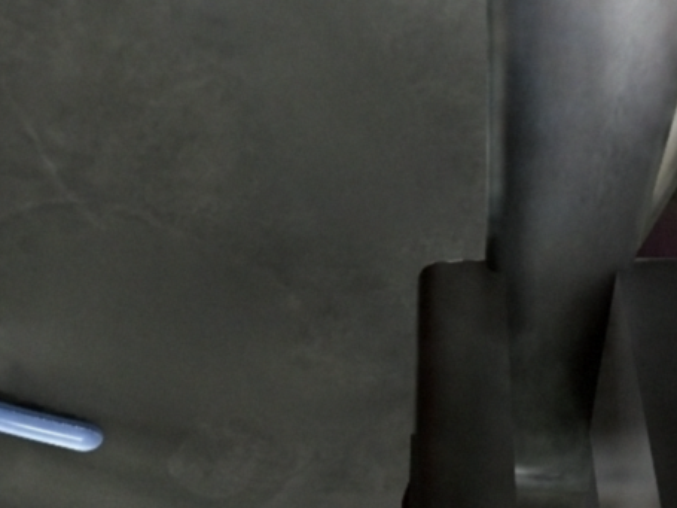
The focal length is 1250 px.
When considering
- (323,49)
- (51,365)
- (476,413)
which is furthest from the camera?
(51,365)

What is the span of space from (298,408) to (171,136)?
5.91 inches

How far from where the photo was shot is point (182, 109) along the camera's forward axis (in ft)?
1.375

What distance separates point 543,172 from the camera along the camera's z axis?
3.42 inches

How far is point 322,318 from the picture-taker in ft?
1.598

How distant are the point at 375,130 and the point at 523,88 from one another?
340 mm

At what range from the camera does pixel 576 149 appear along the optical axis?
85 mm

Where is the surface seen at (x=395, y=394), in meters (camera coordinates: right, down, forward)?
(0.023, 0.058, 0.517)

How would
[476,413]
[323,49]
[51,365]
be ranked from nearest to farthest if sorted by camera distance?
[476,413], [323,49], [51,365]

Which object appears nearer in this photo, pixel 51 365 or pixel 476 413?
pixel 476 413

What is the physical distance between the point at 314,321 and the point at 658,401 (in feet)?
1.324

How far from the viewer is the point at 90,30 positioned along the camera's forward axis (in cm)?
39.9

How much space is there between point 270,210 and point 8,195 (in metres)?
0.093

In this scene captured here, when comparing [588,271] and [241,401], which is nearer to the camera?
[588,271]

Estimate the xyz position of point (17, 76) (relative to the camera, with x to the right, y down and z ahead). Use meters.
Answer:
(-0.105, -0.058, 0.414)

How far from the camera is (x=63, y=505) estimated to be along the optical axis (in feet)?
1.924

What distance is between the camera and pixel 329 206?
44.6 cm

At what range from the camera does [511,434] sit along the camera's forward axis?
0.085m

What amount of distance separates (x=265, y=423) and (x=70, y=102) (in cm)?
17.8

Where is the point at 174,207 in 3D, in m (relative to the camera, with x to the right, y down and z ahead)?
(-0.059, -0.017, 0.451)

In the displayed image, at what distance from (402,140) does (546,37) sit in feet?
1.132

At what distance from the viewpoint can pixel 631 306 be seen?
92 millimetres

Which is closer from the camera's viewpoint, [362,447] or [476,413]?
[476,413]
